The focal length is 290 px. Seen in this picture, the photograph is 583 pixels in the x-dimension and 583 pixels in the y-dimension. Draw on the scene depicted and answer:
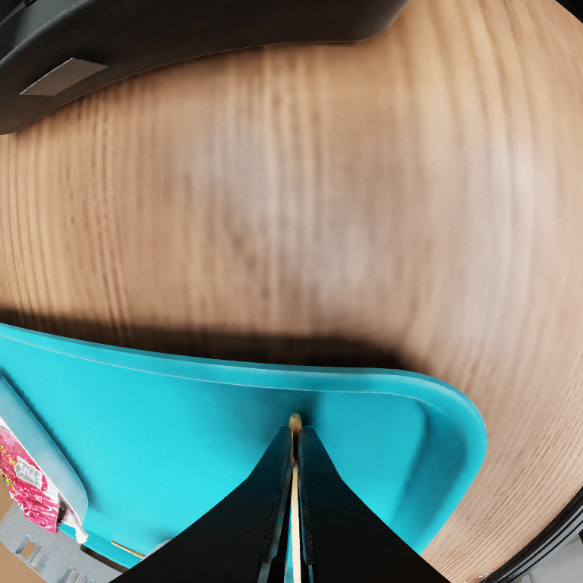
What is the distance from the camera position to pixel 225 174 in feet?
0.245

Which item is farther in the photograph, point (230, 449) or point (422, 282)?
point (230, 449)

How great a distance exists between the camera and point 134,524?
0.156 meters

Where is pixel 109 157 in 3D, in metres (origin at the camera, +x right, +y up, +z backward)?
(-0.059, 0.044, -0.077)

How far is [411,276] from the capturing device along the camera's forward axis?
7.6cm

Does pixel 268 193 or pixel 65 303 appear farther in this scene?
pixel 65 303

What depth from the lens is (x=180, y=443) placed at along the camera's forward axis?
106 millimetres

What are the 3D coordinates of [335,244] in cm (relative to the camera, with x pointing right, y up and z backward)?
(1.2, 1.3, -7.7)

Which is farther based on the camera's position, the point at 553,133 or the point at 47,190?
the point at 47,190

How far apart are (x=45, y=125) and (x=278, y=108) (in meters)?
0.097

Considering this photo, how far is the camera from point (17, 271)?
98 mm

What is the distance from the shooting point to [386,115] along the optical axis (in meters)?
0.064

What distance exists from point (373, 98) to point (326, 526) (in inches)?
3.73

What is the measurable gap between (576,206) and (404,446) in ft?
0.338

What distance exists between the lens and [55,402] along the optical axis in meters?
0.117

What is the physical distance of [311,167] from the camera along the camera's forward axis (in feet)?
0.234
